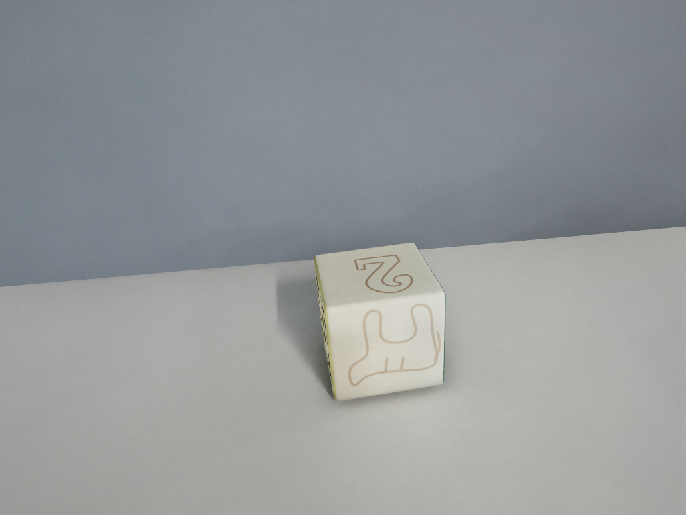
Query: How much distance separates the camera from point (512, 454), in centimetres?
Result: 12
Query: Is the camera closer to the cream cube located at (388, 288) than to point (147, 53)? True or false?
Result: true
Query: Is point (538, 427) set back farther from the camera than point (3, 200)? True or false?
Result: false
